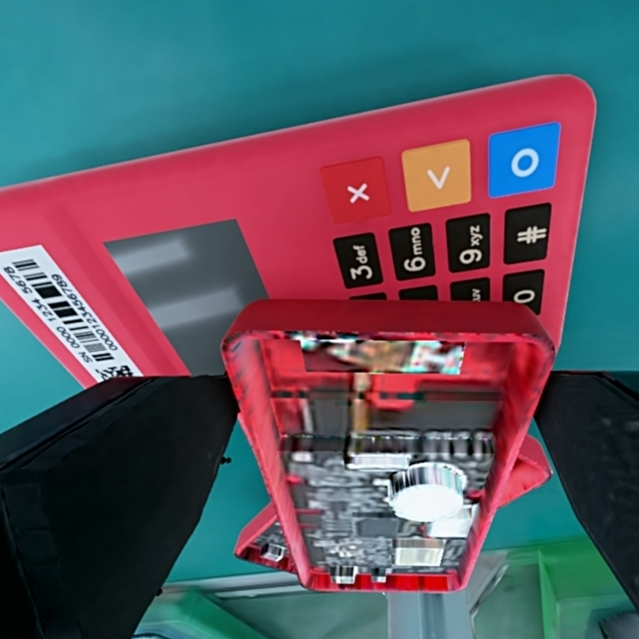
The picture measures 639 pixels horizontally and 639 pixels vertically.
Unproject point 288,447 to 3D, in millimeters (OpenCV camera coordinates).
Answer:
(-5, 33, 93)

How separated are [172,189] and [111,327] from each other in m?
0.039

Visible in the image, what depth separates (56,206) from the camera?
0.076 meters

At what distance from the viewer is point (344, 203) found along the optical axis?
0.063 meters

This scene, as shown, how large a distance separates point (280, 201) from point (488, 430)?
0.074 meters

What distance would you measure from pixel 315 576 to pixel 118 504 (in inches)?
4.81

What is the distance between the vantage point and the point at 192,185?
6.8 cm

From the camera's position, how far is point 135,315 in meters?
0.089

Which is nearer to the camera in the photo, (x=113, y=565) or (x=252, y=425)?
(x=113, y=565)

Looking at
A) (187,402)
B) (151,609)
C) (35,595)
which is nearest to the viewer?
(35,595)

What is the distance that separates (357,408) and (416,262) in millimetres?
39

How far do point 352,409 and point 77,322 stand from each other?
6.6 cm

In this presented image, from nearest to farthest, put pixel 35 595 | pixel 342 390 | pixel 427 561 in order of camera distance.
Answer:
1. pixel 35 595
2. pixel 342 390
3. pixel 427 561

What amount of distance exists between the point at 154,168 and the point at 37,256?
0.032 m

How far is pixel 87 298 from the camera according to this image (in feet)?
0.283

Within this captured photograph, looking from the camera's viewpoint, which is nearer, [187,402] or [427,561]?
[187,402]

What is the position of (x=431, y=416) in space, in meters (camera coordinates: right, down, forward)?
(0.030, 0.024, 0.082)

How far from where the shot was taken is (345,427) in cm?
8.9

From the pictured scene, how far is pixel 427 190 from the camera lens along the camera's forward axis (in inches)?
2.30

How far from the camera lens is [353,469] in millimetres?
90

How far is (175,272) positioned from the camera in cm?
8.0

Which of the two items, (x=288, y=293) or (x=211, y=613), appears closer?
(x=288, y=293)

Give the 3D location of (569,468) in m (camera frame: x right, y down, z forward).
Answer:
(0.046, 0.027, 0.054)
